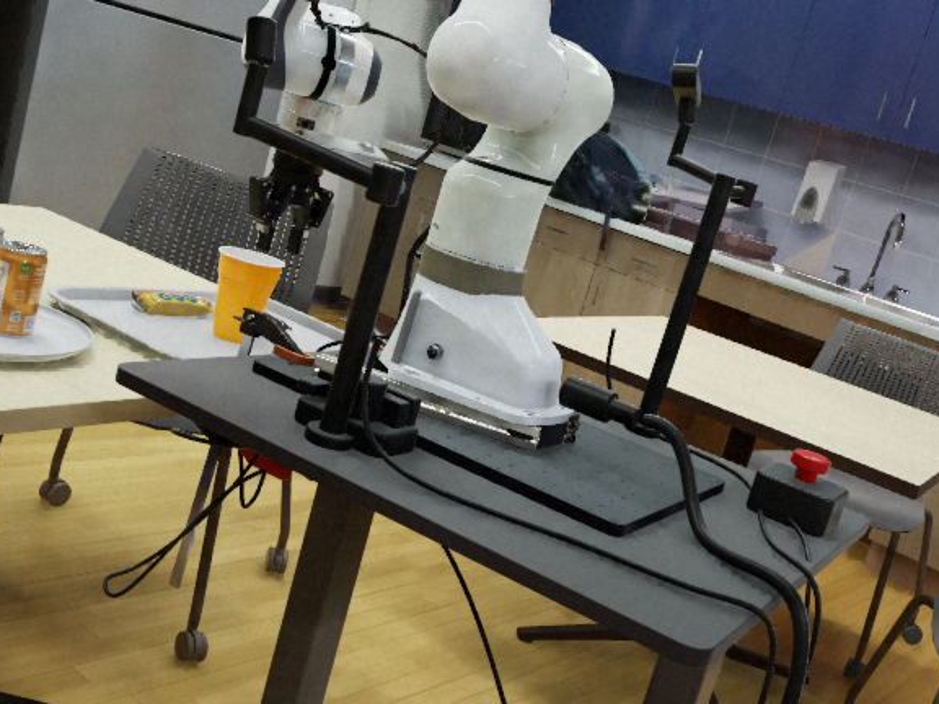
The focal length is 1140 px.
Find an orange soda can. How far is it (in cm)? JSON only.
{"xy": [5, 286], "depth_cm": 130.0}
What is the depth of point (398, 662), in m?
2.347
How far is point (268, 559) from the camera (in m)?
2.548
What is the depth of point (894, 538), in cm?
290.3
